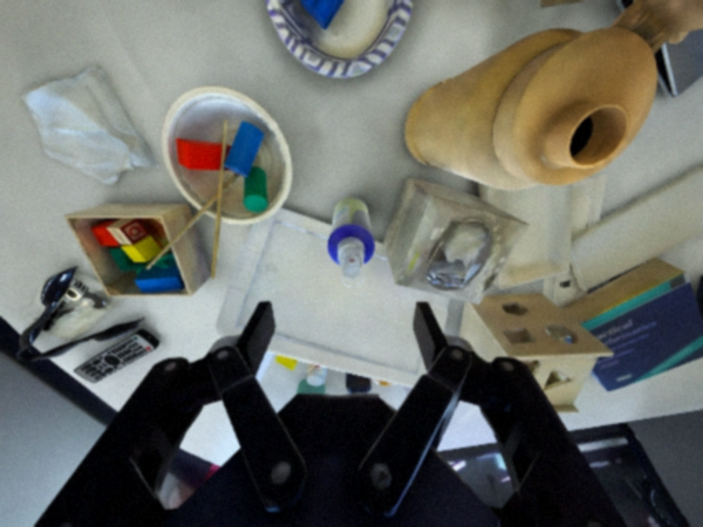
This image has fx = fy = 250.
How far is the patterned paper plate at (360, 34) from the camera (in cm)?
26.5
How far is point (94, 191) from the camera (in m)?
0.369
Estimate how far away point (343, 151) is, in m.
0.344
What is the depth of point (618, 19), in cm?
11.5
